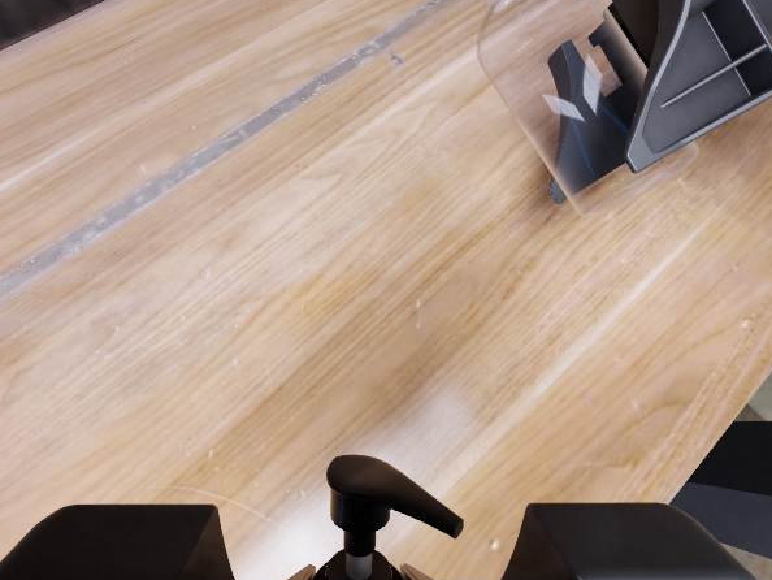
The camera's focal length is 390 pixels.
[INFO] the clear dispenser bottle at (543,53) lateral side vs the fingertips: right
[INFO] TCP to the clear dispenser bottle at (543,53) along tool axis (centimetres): 13.1
